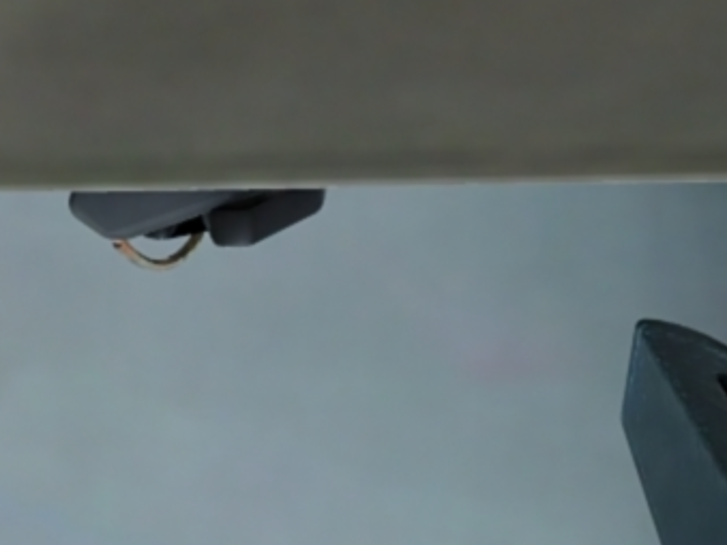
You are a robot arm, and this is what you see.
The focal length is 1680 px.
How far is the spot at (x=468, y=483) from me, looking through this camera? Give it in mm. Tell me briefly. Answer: Maybe 878 mm.
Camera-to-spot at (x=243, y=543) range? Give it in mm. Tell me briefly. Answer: 910 mm.
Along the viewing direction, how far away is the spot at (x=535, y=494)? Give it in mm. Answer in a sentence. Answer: That's 873 mm.
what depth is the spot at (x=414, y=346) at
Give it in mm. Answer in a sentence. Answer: It's 869 mm away.
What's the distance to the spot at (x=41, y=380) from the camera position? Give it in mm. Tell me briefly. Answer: Looks like 915 mm.
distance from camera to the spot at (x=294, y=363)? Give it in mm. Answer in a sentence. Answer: I'd say 884 mm.
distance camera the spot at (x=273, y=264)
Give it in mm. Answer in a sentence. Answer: It's roughly 875 mm from the lens.
